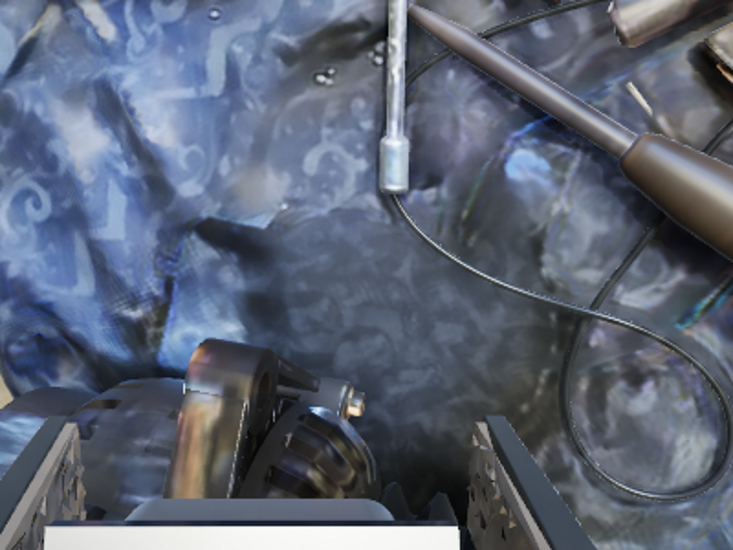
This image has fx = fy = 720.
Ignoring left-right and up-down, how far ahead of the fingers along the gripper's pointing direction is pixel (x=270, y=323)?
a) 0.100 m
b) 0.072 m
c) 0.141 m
c

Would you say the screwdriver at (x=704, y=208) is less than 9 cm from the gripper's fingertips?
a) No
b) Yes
a

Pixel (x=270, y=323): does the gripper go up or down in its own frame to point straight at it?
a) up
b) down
b

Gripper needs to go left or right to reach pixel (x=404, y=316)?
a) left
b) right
b

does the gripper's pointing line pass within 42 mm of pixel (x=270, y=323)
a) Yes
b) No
a

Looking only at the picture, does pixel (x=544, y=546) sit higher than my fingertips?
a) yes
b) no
b

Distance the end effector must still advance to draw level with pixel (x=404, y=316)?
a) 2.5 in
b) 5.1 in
b

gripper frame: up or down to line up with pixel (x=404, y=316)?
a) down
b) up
a

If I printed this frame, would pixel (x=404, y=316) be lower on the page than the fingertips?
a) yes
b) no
b

